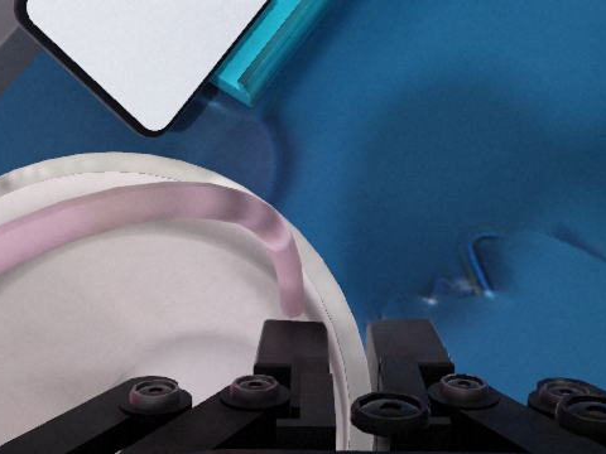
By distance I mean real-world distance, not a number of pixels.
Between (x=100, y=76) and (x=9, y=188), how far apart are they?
22.2 cm

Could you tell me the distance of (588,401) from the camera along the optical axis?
7.2 cm

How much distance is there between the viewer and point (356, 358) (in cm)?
10.7

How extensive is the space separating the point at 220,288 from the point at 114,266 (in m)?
0.017

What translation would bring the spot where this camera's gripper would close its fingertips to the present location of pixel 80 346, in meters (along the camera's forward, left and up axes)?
(0.032, 0.044, -0.002)

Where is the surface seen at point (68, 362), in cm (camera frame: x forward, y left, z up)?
(16.0, 4.0, -2.3)

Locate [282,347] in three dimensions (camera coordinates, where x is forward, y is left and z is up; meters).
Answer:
(0.108, 0.002, -0.014)

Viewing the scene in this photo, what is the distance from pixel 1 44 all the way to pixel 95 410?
317mm

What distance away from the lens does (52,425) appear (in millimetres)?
86

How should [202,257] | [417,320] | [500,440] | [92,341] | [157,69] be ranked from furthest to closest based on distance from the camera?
[157,69] → [92,341] → [202,257] → [417,320] → [500,440]

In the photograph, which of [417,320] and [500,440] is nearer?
[500,440]

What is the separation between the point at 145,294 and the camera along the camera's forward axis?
0.511ft

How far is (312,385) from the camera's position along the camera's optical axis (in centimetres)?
9.6

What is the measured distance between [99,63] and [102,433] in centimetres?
26.6

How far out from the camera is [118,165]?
120mm

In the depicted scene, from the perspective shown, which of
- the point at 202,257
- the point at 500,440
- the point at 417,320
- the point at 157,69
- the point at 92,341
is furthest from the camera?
the point at 157,69

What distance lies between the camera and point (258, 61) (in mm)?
361

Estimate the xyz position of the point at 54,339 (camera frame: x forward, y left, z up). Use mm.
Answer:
(153, 41, -19)

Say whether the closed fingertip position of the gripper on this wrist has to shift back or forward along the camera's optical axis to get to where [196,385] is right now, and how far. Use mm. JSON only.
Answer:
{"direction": "forward", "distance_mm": 45}

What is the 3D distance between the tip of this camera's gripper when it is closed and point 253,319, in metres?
0.035

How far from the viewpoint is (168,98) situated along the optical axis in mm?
352

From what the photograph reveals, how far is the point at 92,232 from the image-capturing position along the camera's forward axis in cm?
7.4

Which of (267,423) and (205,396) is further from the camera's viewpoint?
(205,396)

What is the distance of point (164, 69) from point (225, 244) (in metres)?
0.229

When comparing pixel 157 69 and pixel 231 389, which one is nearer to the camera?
pixel 231 389

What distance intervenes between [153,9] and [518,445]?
28.7 centimetres
